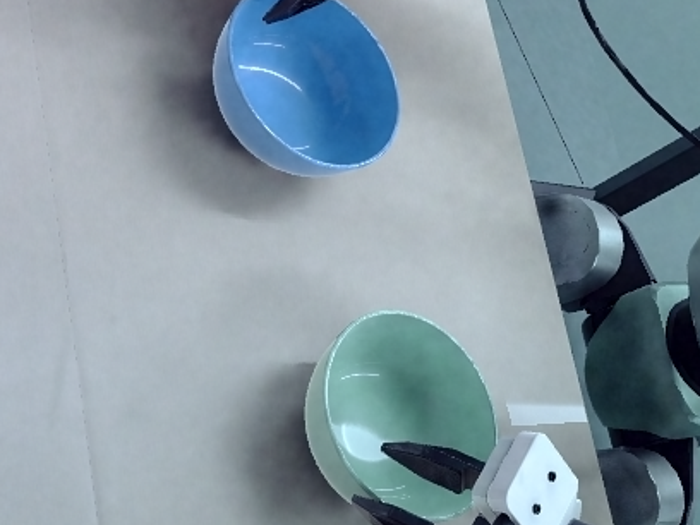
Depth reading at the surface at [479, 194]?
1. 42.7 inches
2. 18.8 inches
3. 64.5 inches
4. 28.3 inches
1

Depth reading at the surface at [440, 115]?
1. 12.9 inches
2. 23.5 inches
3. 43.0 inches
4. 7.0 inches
3

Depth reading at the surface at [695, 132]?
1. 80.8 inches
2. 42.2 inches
1

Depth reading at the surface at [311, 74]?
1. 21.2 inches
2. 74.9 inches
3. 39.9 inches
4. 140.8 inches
3

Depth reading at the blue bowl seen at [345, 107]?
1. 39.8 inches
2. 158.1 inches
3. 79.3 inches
1

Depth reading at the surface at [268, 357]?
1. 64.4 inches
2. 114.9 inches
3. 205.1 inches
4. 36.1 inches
4

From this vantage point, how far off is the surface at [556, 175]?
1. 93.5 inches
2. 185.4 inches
1

